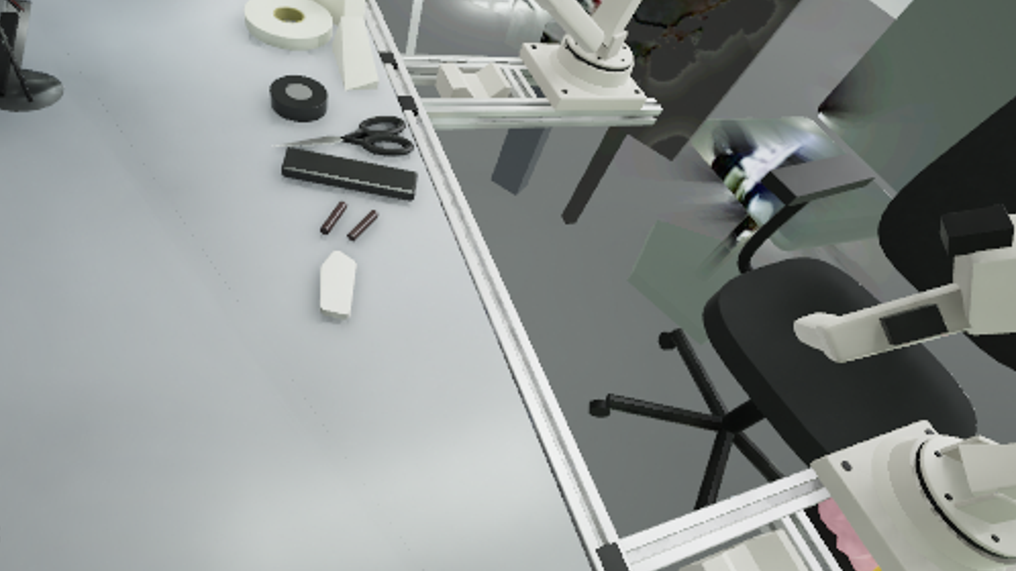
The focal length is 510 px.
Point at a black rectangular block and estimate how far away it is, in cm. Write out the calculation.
Position in the image: (298, 162)
Edges: (283, 161), (415, 187)
Size in the image = √((415 − 283)² + (187 − 161)²) = 135 px
Physical size ≈ 14.1 cm
Depth = focal length × physical size / size in the image = 510 × 14.1 / 135 = 53.3 cm
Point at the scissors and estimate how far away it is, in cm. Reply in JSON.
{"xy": [390, 135], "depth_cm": 61.3}
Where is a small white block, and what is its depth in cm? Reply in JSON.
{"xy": [335, 302], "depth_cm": 46.4}
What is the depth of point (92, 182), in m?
0.492
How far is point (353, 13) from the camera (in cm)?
73.4
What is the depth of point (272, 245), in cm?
49.7
